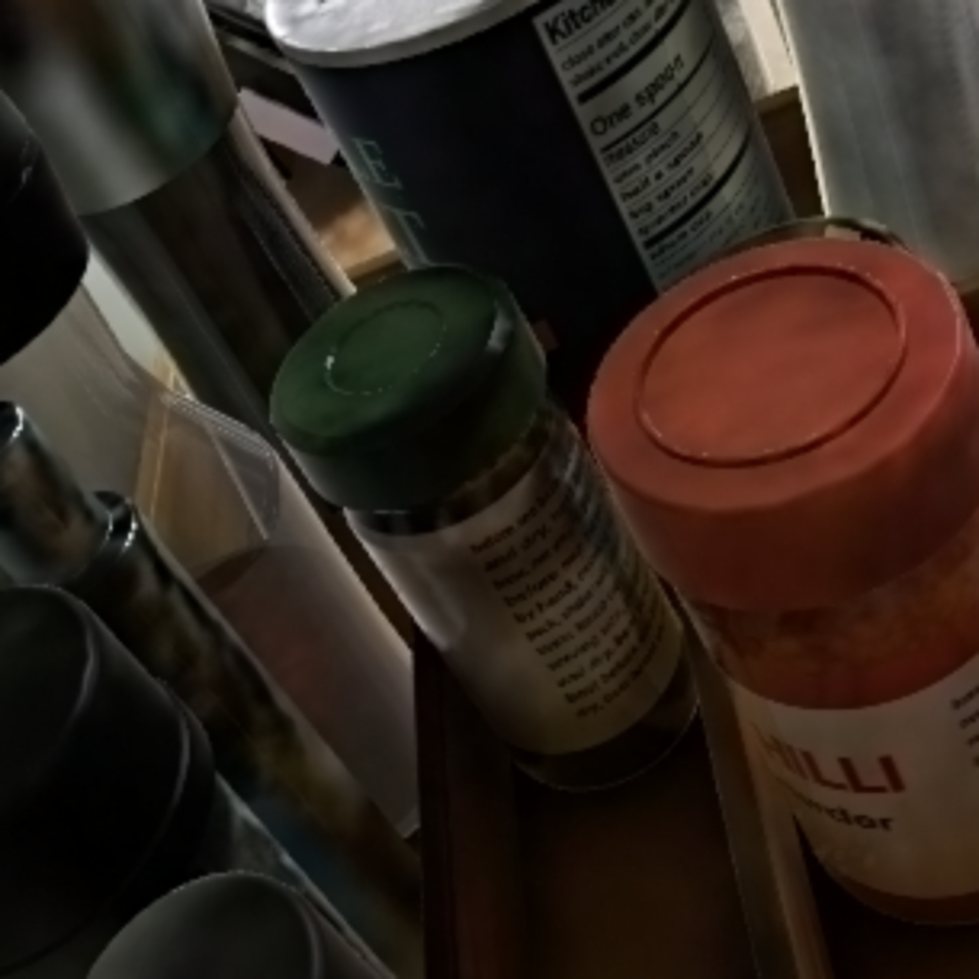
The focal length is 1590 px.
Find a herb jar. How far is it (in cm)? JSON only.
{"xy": [489, 569], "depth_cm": 27.9}
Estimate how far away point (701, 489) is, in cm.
20.9
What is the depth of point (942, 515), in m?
0.209
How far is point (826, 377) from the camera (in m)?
0.214
